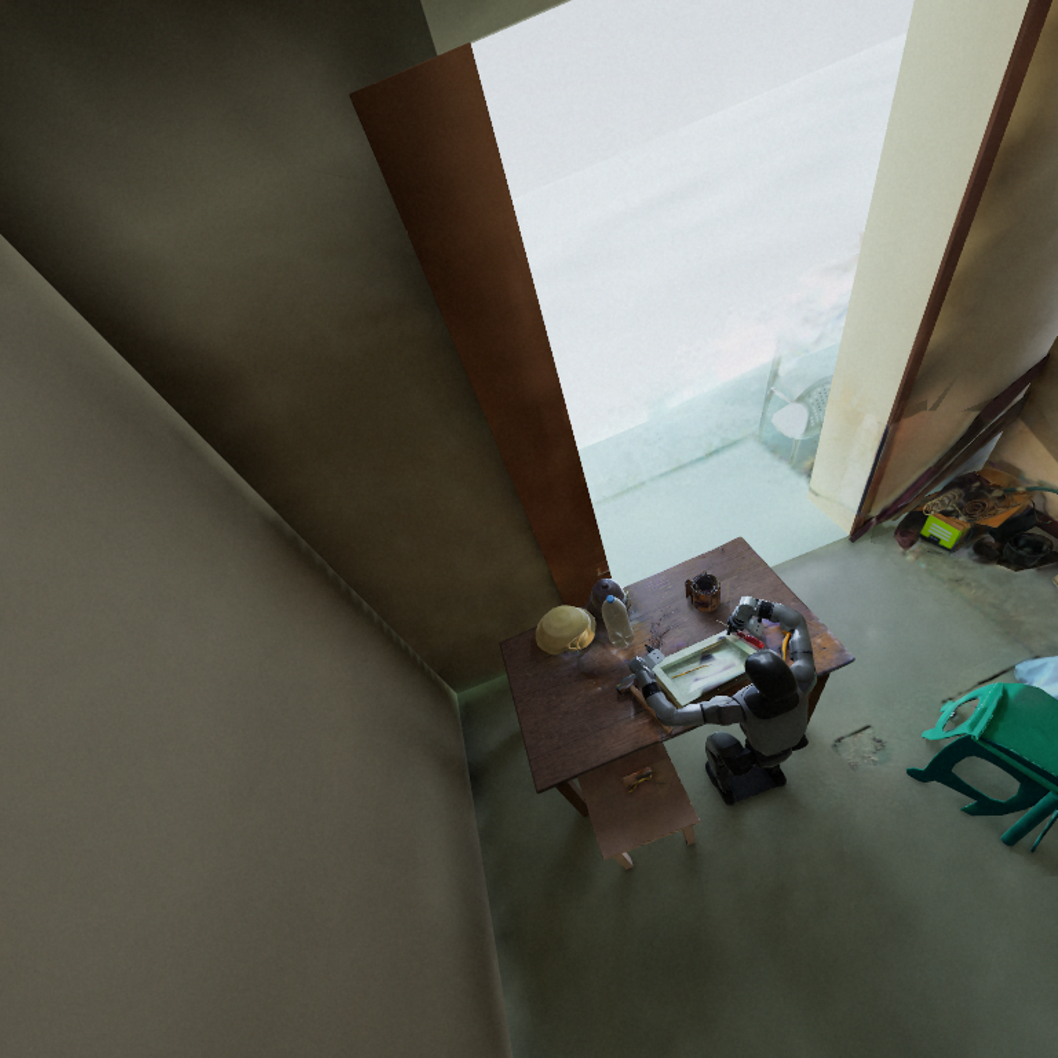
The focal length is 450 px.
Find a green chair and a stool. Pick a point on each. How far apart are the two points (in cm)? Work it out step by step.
Green chair: pixel (1031, 719), depth ≈ 169.7 cm
Stool: pixel (661, 813), depth ≈ 174.2 cm
Gap across the image ≈ 142.3 cm
Depth gap = 174.2 − 169.7 = 4.5 cm
Total distance = √(gap across the image² + depth gap²) = √(142.3² + 4.5²) = 142.4 cm
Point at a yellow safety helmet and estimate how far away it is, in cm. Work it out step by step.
Position in the image: (558, 637)
Opposite edges: (536, 630), (594, 630)
Apparent size = 594 − 536 = 58 px
True size ≈ 26.7 cm
Depth = focal length × true size ÷ apparent size = 450 × 26.7 ÷ 58 = 207.2 cm
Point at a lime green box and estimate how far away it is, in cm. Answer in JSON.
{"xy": [938, 533], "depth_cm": 260.4}
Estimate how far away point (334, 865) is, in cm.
128.7
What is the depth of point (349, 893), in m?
1.30
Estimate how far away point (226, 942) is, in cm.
91.5
